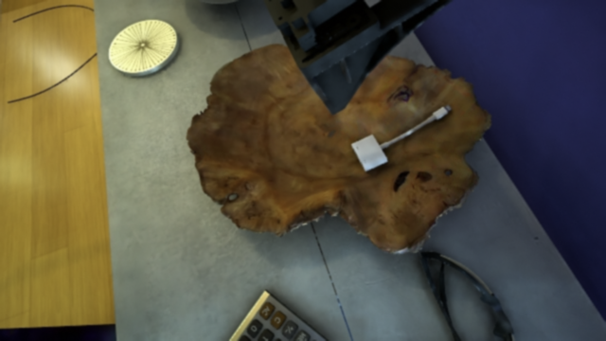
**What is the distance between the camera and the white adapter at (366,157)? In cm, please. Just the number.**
35.6

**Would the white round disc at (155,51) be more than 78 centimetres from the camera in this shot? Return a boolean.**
false

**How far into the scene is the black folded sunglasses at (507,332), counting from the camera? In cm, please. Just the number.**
26.9

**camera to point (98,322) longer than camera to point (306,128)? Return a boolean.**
true

